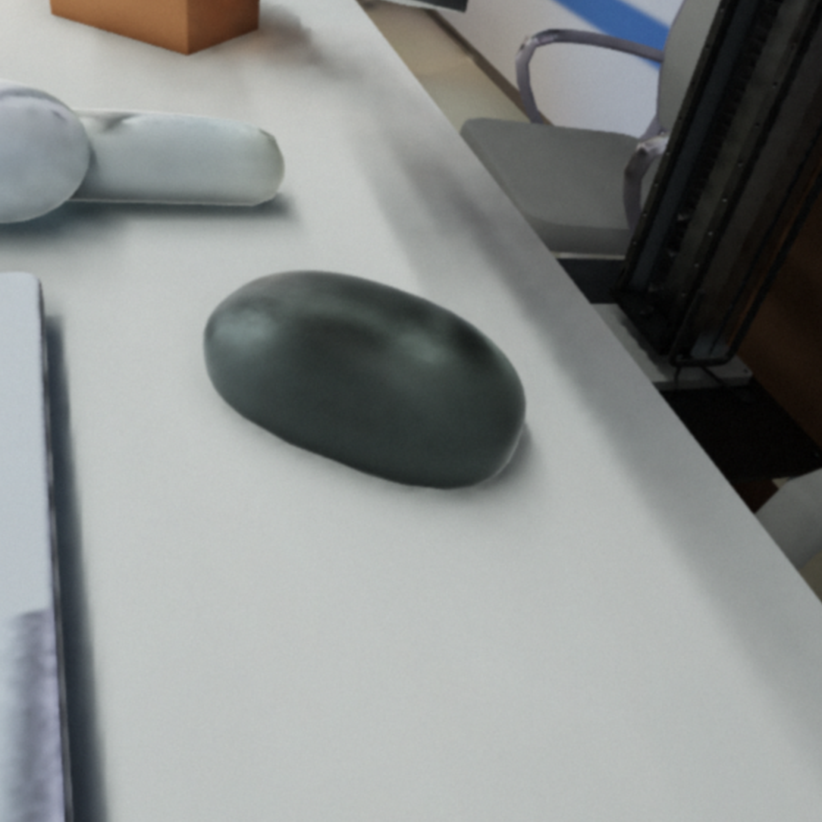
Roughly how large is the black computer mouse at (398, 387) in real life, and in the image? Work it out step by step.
Real size ≈ 9.8 cm
Opposite edges: (211, 312), (519, 436)
Size in the image = √((519 − 211)² + (436 − 312)²) = 332 px
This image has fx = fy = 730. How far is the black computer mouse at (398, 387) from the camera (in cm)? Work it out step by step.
Distance = focal length × real size ÷ size in the image = 730 × 9.8 ÷ 332 = 21.5 cm
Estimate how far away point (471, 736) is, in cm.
15.7
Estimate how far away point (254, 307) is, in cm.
21.3
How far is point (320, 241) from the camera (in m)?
0.311
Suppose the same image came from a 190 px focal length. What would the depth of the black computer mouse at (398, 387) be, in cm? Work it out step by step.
Distance = focal length × real size ÷ size in the image = 190 × 9.8 ÷ 332 = 5.6 cm
